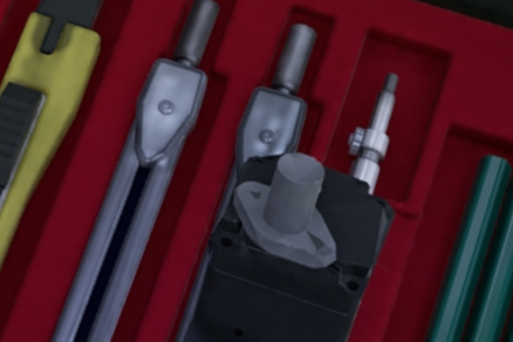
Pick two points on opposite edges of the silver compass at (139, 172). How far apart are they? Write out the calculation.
True size ≈ 1.2 cm
Edges: (117, 165), (169, 183)
Size in pixels = √((169 − 117)² + (183 − 165)²) = 55 px
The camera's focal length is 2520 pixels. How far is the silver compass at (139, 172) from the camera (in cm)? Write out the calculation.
Distance from the camera = focal length × true size / size in pixels = 2520 × 1.2 / 55 = 55.0 cm
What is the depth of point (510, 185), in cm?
53.5
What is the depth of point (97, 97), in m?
0.541
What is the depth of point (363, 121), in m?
0.545
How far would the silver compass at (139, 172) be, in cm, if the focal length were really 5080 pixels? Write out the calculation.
Distance from the camera = focal length × true size / size in pixels = 5080 × 1.2 / 55 = 110.8 cm
